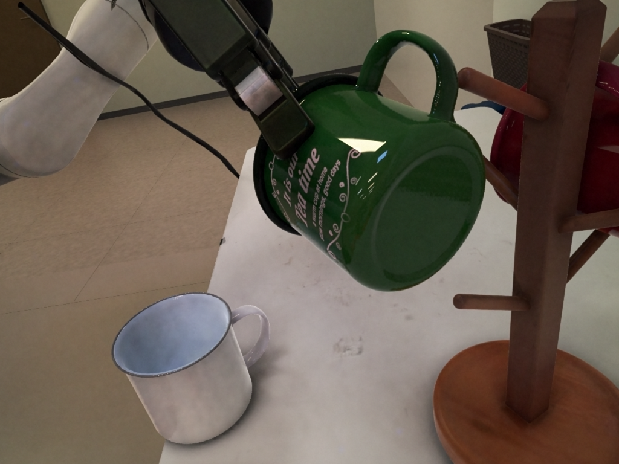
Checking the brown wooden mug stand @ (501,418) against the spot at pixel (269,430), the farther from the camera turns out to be the spot at pixel (269,430).
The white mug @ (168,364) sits 18.3 inches from the camera.
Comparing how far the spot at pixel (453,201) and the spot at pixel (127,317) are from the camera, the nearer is the spot at pixel (453,201).
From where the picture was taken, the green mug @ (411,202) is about 7.1 inches away.
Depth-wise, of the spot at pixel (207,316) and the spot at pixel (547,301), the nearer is the spot at pixel (547,301).
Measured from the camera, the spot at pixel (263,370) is 18.5 inches away.
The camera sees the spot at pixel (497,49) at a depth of 48.0 inches.
